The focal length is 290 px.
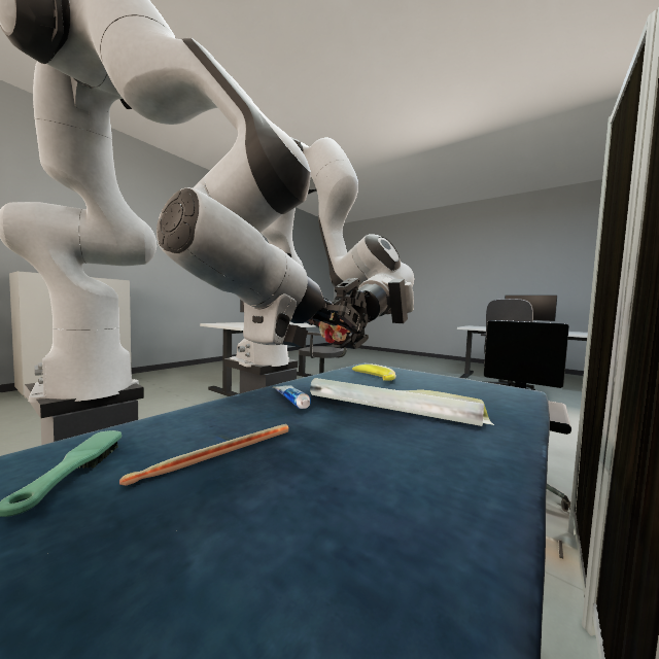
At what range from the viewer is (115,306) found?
2.102ft

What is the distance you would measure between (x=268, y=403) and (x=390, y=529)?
0.420 metres

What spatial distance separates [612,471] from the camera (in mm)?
840

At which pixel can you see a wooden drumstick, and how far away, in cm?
(168, 466), 37.4 cm

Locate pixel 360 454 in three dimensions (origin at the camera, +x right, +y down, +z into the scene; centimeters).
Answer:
(4.7, 18.8, 44.2)

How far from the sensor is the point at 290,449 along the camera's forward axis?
1.479 feet

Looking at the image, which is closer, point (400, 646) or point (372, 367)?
point (400, 646)

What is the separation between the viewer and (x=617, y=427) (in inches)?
32.70

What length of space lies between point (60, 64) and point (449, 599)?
816mm

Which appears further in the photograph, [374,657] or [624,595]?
[624,595]

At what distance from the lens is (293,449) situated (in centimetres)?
45.1

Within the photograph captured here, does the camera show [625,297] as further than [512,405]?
Yes

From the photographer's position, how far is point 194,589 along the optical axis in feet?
0.739

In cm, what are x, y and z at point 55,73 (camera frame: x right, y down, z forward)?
(-45.6, -42.5, 49.0)

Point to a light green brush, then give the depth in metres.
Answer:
(89,455), 0.374 metres

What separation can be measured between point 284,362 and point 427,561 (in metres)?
0.787

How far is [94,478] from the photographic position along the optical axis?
14.26 inches

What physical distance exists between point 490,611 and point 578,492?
1490mm

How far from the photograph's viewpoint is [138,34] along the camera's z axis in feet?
1.220
